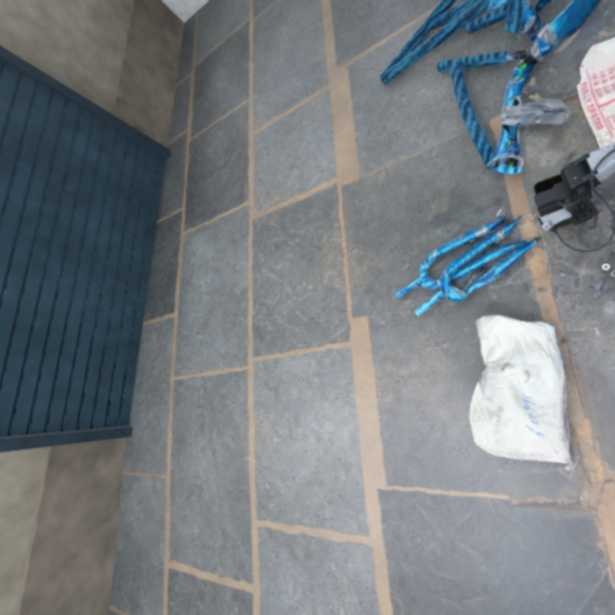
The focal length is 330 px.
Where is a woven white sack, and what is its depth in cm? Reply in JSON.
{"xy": [515, 393], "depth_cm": 100.4}
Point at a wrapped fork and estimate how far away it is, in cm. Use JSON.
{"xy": [479, 231], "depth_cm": 120.8}
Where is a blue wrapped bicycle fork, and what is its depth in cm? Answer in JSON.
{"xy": [444, 286], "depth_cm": 124.6}
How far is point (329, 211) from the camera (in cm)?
171.9
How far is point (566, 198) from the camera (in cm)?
87.3
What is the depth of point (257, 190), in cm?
206.5
